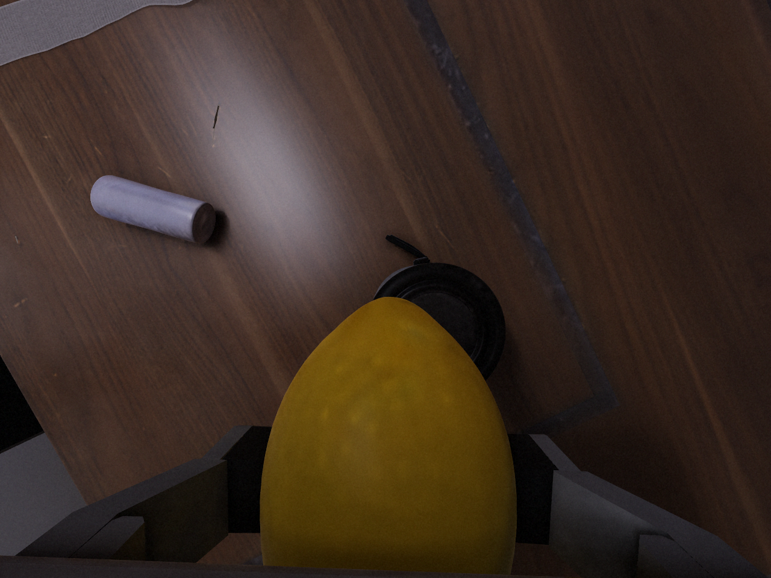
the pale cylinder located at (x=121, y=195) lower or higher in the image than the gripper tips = higher
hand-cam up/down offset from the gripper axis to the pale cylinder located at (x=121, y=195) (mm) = up 111
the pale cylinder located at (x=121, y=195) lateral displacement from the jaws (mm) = left 210
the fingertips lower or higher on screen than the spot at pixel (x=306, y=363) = lower
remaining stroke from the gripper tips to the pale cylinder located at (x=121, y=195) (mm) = 146
